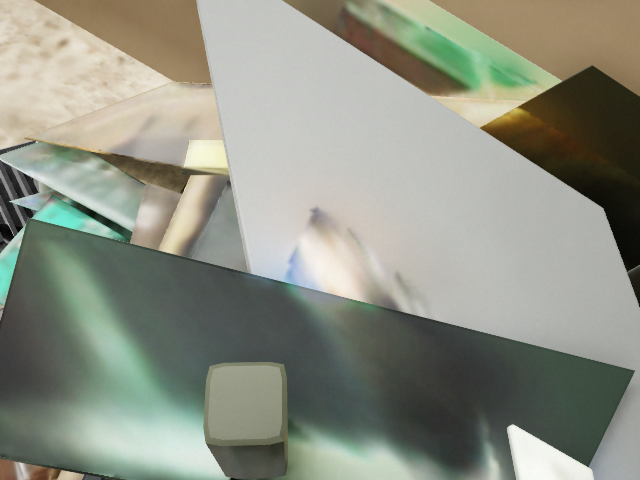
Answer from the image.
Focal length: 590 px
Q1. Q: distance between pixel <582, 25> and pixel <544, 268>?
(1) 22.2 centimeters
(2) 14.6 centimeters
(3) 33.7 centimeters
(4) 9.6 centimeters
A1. (2) 14.6 centimeters

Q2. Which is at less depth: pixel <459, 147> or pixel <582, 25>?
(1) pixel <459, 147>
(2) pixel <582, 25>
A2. (1) pixel <459, 147>

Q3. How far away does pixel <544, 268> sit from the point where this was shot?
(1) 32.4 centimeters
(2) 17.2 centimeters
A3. (2) 17.2 centimeters

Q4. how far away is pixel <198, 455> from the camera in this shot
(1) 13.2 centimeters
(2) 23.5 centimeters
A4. (1) 13.2 centimeters

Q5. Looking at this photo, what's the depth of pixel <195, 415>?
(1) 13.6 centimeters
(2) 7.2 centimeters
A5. (1) 13.6 centimeters

